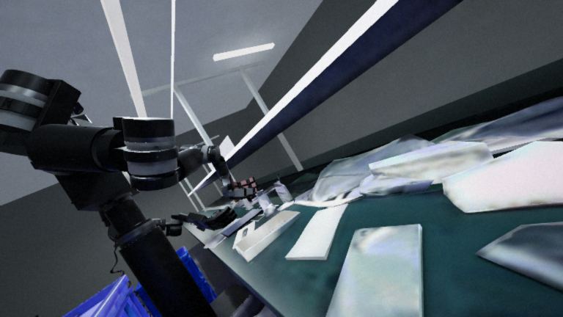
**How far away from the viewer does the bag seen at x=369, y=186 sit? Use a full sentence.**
The estimated depth of the bag seen at x=369, y=186 from the camera is 567 millimetres.

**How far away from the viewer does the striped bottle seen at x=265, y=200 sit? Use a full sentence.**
The estimated depth of the striped bottle seen at x=265, y=200 from the camera is 975 millimetres.

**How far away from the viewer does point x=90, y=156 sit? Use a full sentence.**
The estimated depth of point x=90, y=156 from the camera is 413 millimetres.

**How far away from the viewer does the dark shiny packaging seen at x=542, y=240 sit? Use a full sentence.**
The estimated depth of the dark shiny packaging seen at x=542, y=240 from the camera is 230 millimetres.

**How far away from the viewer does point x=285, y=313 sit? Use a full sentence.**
The estimated depth of point x=285, y=313 from the camera is 351 millimetres.

